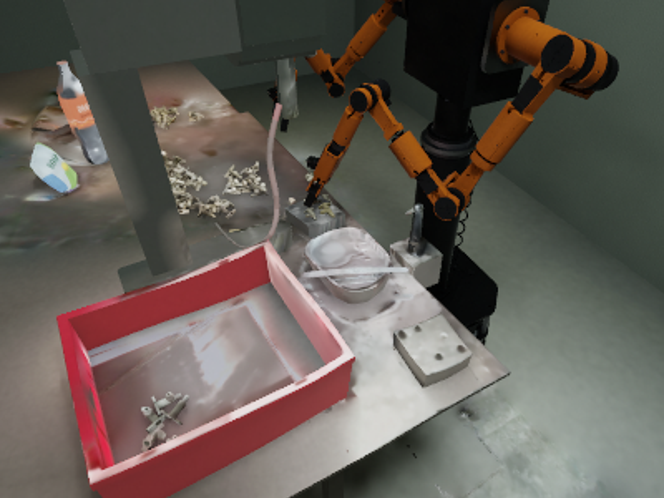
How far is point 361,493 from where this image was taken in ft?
5.39

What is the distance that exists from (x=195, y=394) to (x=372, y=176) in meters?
2.37

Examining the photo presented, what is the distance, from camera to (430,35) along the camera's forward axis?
124.1cm

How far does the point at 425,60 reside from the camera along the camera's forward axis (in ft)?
4.23

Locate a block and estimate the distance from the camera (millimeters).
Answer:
(445, 351), 1055 millimeters

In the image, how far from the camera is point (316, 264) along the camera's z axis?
4.137 ft

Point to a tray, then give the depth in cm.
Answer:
(371, 254), 130.4 cm

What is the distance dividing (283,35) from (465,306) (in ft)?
3.75

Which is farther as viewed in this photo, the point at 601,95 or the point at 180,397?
the point at 601,95

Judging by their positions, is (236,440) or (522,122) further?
(522,122)

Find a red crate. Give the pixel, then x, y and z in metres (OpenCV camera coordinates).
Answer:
(213, 312), at (-0.277, 0.152, 1.165)

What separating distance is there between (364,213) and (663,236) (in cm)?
154.2

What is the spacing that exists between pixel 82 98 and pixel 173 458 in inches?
49.46

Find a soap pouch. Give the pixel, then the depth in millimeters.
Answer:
(67, 180), 1610 millimeters

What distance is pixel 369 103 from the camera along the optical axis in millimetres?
1064

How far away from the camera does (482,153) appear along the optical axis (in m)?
1.05

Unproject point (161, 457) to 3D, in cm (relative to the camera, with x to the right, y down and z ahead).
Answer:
(-27.5, 34.0, 80.0)

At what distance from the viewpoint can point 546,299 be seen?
2.32m

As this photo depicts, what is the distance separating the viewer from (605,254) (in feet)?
8.39

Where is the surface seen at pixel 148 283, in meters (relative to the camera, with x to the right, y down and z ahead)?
(-0.441, 0.084, 1.212)

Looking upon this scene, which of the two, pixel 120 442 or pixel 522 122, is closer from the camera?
pixel 120 442
